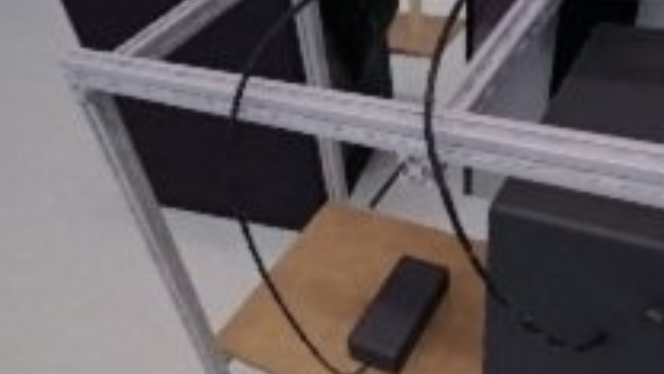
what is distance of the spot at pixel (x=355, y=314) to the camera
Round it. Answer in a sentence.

The spot at pixel (x=355, y=314) sits about 0.72 m away.

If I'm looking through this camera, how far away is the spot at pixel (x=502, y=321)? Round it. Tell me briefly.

0.44 m from the camera.

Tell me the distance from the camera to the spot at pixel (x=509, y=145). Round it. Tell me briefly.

Approximately 0.32 m.

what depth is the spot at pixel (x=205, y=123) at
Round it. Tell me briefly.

About 1.02 m.

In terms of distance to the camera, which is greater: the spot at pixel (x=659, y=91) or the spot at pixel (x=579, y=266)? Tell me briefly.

The spot at pixel (x=659, y=91), I'd say.

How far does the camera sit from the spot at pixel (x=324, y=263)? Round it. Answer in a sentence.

That's 0.79 m.

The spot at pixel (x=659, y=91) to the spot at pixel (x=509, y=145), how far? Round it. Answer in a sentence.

It's about 0.20 m.

